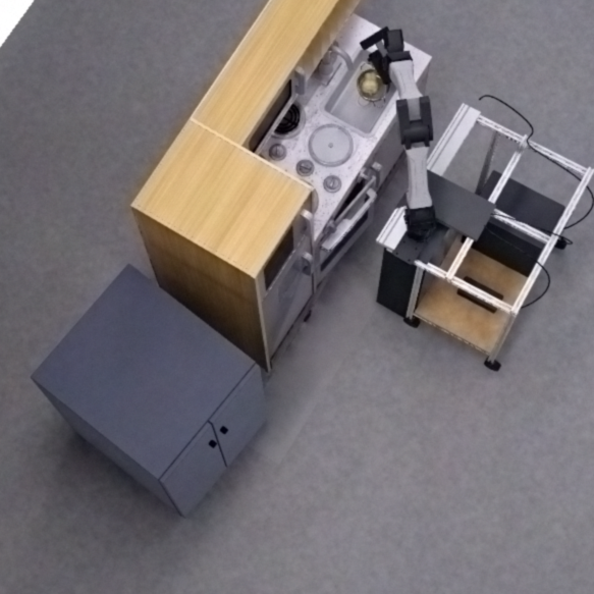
Input: Find the depth of the grey fridge door at (284,290).
Output: 4.44 m
Input: Which lies at a shorter distance from the camera: the freezer door at (304,215) or the surface at (586,311)?
Output: The freezer door at (304,215)
Input: Tell me how far into the scene the microwave door at (295,84) sits, measured from the camera.
Output: 4.19 m
Input: which is nearer, the surface at (228,530) or the surface at (250,125)
Output: The surface at (250,125)
Input: how far away is the grey fridge door at (284,290) from the microwave door at (295,84)
Output: 0.63 m
Input: From the camera, how far is the surface at (254,451)?
Output: 4.85 m
Input: How far off is the freezer door at (304,215) from the surface at (534,117)?
Output: 1.47 m
